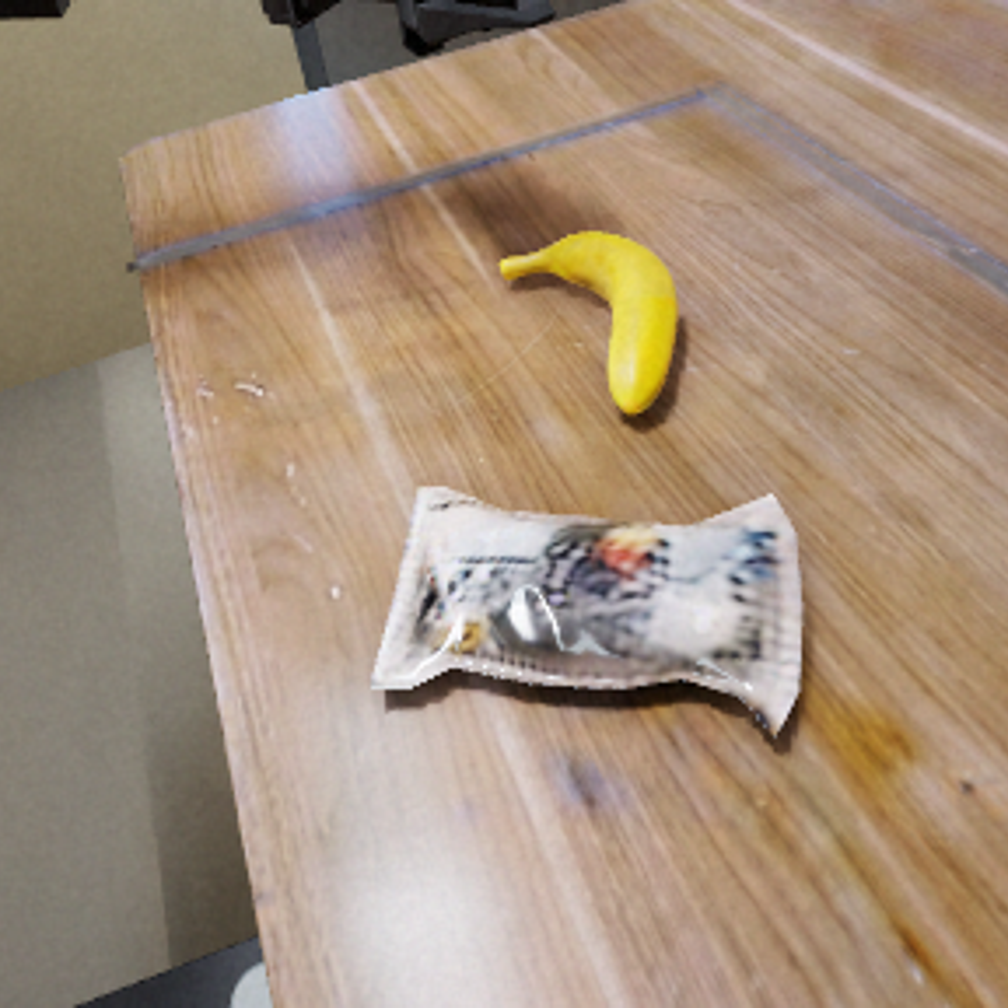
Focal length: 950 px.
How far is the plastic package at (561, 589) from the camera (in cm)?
40.1
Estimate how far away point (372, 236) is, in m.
0.669
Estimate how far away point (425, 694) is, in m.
0.399
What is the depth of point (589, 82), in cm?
78.6
